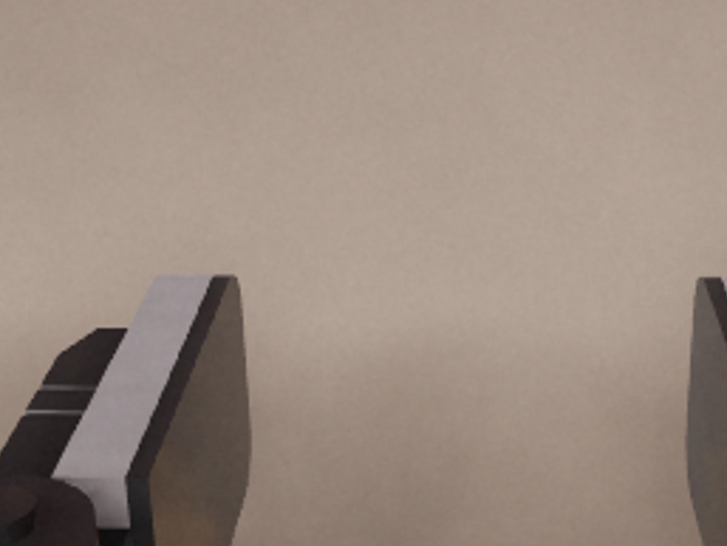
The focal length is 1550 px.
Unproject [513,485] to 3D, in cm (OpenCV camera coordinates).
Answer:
(1.8, 2.5, 18.3)

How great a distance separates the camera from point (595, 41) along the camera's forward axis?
185 mm

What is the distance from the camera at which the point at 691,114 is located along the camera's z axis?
18.3 centimetres

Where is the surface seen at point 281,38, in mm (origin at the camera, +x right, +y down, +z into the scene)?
(-10, -28, 188)

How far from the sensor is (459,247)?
0.185 m

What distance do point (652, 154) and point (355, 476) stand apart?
52 mm

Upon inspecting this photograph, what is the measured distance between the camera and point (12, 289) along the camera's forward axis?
0.190m

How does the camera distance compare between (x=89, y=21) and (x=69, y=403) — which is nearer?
(x=69, y=403)

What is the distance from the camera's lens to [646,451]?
0.181 meters

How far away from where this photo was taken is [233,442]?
13.8cm

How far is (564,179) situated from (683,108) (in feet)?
0.055

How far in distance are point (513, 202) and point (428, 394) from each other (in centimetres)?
2.5

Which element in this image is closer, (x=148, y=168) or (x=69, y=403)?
(x=69, y=403)

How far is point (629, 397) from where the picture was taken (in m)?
0.182

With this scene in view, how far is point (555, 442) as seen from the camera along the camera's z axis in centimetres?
18.2

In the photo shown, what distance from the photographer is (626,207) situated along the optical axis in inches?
7.21

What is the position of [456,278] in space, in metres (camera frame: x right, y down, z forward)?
(0.011, 0.001, 0.185)

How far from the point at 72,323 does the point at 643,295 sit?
0.225 feet

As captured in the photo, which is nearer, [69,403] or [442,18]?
[69,403]

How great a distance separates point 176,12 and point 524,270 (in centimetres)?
5.2
